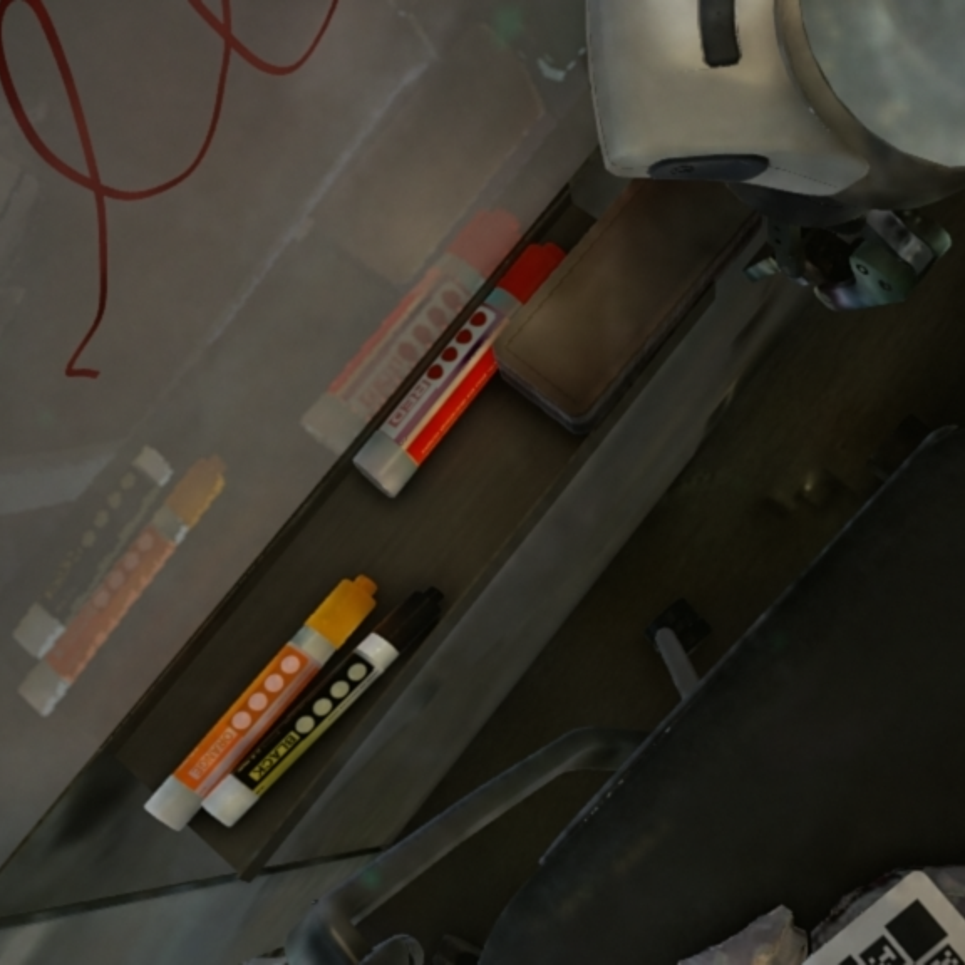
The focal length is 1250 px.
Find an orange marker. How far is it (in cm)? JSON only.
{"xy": [180, 793], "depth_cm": 48.9}
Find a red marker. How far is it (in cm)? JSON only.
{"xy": [458, 377], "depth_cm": 52.4}
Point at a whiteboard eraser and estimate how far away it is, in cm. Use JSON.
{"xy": [632, 299], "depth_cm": 51.1}
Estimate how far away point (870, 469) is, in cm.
137.3
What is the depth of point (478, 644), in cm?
105.0
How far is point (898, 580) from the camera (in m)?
0.64
